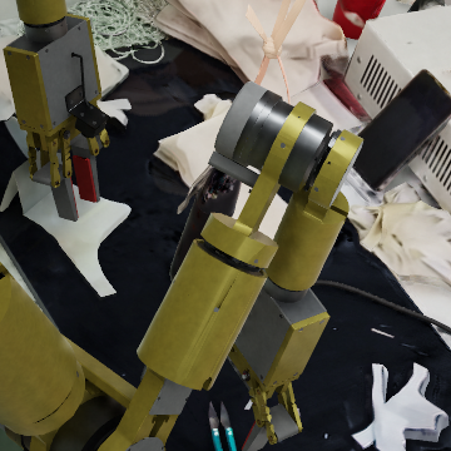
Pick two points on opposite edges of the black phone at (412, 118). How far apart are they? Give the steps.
True size ≈ 15.7 cm
Edge pixels: (357, 174), (444, 87)
Size in pixels = √((444 - 357)² + (174 - 87)²) = 123 px
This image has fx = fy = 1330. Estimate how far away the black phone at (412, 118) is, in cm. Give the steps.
Depth = focal length · true size / size in pixels = 1330 · 15.7 / 123 = 169.8 cm
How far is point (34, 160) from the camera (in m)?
1.40
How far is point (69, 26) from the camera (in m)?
1.36
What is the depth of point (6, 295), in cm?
91.4
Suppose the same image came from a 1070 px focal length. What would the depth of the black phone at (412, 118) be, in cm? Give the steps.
Depth = focal length · true size / size in pixels = 1070 · 15.7 / 123 = 136.6 cm
